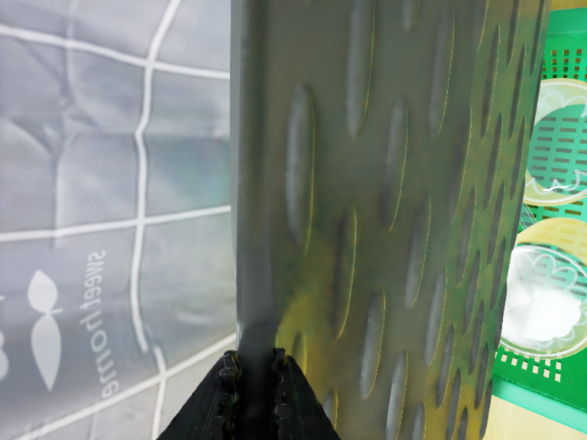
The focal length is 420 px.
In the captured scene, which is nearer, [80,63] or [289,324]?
[289,324]

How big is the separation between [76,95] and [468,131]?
287 mm

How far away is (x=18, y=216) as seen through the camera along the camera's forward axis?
0.319m

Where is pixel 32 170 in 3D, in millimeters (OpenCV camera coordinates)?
(-191, -36, 310)

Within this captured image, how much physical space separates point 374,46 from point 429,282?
0.304 ft

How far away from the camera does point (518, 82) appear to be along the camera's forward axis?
19.7cm

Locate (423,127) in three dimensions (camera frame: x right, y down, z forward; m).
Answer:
(0.044, -0.031, 0.143)

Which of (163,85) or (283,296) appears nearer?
(283,296)

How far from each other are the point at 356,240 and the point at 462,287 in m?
0.089

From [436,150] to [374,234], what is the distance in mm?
40

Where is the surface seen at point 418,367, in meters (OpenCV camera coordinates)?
(0.052, 0.062, 0.178)

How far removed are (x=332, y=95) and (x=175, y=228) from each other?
34.0 cm

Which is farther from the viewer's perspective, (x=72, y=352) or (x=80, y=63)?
(x=72, y=352)

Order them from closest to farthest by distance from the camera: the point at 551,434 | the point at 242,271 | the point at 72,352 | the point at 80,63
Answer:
1. the point at 242,271
2. the point at 80,63
3. the point at 72,352
4. the point at 551,434

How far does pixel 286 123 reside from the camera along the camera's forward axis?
0.107m

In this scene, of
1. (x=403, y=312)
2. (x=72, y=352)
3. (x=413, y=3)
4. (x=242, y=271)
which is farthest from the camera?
(x=72, y=352)

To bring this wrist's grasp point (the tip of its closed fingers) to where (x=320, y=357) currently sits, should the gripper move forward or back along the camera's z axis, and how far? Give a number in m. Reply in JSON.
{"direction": "forward", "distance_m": 0.034}

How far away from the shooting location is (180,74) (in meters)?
0.376

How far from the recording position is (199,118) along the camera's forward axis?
0.419 metres

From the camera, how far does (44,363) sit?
13.05 inches

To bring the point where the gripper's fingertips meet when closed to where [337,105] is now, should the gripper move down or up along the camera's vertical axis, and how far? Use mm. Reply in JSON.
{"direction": "up", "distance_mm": 66}

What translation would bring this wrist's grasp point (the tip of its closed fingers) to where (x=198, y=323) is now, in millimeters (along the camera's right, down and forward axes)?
(-91, 73, 348)

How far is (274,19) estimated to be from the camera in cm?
9.9

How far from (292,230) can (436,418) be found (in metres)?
0.152

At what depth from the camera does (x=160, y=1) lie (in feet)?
1.038

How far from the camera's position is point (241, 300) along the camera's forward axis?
0.097m

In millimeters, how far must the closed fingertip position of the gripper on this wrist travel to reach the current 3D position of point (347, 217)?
52
